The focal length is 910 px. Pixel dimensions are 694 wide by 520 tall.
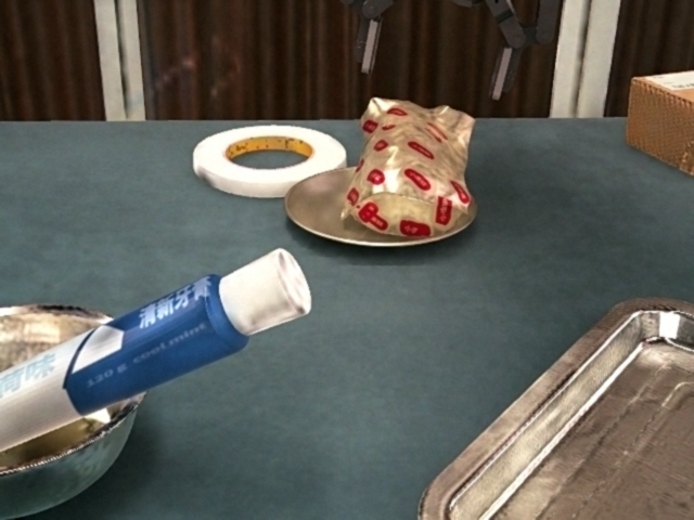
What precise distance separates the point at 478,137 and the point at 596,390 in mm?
384

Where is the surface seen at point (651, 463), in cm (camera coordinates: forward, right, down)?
(41.6, 13.9, 9.3)

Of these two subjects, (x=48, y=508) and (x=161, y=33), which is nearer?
(x=48, y=508)

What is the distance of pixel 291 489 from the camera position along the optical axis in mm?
401

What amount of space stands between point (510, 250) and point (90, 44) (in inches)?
20.82

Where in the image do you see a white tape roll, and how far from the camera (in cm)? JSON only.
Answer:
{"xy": [208, 168], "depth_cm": 69.8}

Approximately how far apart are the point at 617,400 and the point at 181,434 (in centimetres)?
21.7

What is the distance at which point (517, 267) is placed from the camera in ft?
1.935

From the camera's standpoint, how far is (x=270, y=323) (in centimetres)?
36.2

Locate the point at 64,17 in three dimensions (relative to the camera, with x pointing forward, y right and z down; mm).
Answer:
(898, -279, -239)

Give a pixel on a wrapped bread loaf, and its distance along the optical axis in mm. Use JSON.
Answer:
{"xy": [397, 142], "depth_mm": 632}

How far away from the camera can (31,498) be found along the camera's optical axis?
0.363 metres

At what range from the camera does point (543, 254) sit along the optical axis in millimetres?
607

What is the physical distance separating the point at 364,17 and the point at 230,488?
1.168 feet

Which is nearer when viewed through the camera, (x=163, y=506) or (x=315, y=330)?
(x=163, y=506)

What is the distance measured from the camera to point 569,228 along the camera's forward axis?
2.110 ft

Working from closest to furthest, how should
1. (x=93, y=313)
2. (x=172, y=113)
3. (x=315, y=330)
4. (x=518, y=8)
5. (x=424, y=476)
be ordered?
(x=424, y=476) → (x=93, y=313) → (x=315, y=330) → (x=518, y=8) → (x=172, y=113)

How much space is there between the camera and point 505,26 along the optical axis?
613 mm

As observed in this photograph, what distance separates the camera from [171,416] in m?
0.445
